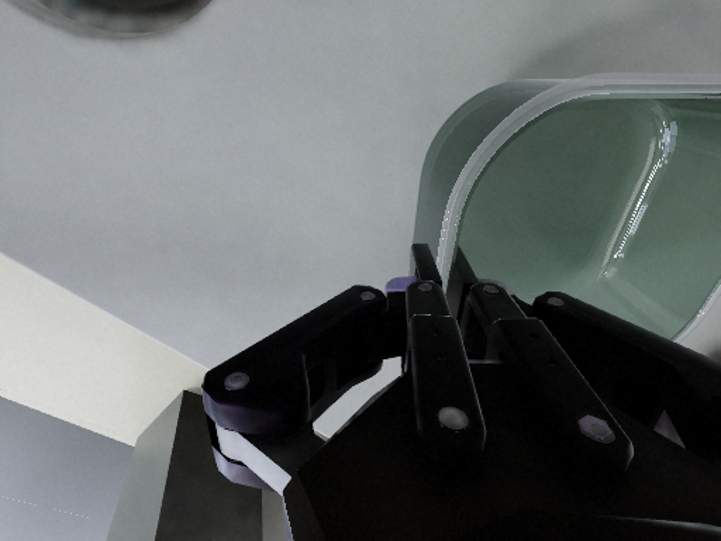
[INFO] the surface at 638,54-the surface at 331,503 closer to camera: The surface at 331,503
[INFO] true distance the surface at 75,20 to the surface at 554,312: 8.0 inches
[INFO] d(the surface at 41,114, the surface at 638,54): 10.4 inches
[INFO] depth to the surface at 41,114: 6.2 inches
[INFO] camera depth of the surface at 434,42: 6.7 inches
